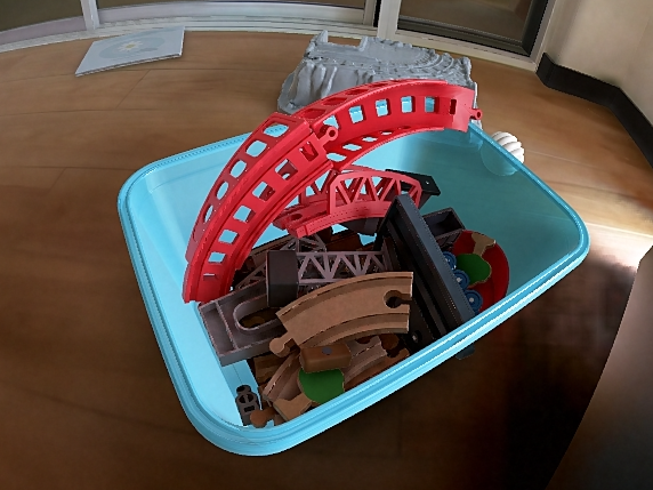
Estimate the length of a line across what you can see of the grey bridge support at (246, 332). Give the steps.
Real size ≈ 5.3 cm
Edges: (230, 292), (256, 355)
Apparent size = √((256 - 230)² + (355 - 292)²) = 68 px
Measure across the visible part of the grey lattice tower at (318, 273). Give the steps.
Real size ≈ 9.7 cm
Edges: (266, 279), (399, 265)
Apparent size = √((399 - 266)² + (279 - 265)²) = 134 px
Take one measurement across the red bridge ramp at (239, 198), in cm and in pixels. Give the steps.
Real size ≈ 5.4 cm
Edges: (216, 179), (270, 223)
Apparent size = √((270 - 216)² + (223 - 179)²) = 70 px
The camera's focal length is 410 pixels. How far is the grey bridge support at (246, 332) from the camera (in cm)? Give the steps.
Distance = focal length × real size / apparent size = 410 × 5.3 / 68 = 32.0 cm
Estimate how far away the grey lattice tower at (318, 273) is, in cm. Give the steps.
Distance = focal length × real size / apparent size = 410 × 9.7 / 134 = 29.7 cm
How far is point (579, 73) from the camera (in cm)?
72.1
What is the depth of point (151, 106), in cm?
59.1
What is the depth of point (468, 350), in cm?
25.6
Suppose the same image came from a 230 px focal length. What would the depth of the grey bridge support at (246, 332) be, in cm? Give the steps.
Distance = focal length × real size / apparent size = 230 × 5.3 / 68 = 17.9 cm
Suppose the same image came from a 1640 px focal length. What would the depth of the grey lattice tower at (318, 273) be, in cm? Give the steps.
Distance = focal length × real size / apparent size = 1640 × 9.7 / 134 = 118.7 cm
